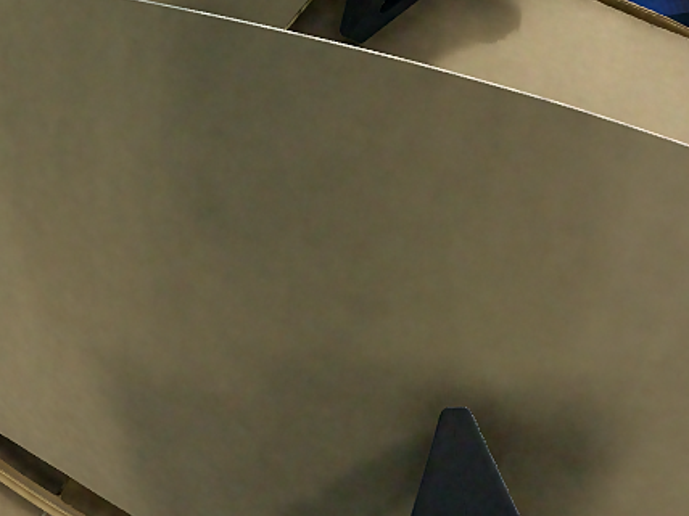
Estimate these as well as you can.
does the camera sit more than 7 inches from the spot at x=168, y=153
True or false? false
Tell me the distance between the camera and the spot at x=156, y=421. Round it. around 6 inches
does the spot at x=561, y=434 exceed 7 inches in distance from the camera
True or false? false
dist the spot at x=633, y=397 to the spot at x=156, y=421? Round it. around 4 inches
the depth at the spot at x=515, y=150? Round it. around 3 inches
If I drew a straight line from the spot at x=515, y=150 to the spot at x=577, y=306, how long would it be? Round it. around 1 inch
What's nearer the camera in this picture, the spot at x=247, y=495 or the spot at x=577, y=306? the spot at x=577, y=306
